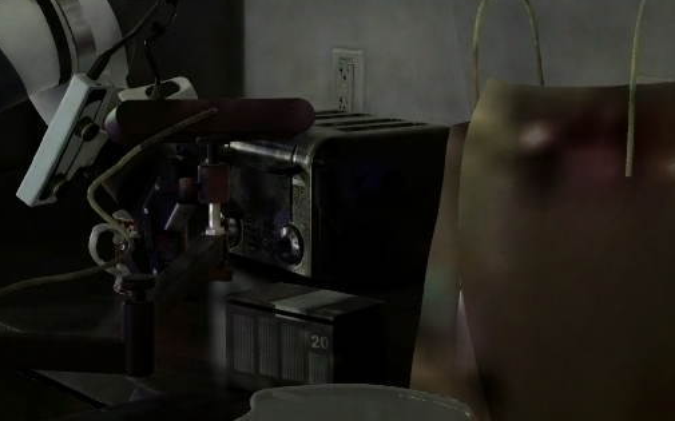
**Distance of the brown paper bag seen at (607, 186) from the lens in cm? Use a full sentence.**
The z-distance from the camera to the brown paper bag seen at (607, 186) is 94.3 cm.

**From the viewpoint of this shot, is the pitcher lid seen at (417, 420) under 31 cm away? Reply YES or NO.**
NO.

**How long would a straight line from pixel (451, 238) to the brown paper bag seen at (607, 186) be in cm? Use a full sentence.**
The 3D distance between pixel (451, 238) and the brown paper bag seen at (607, 186) comes to 10.9 cm.

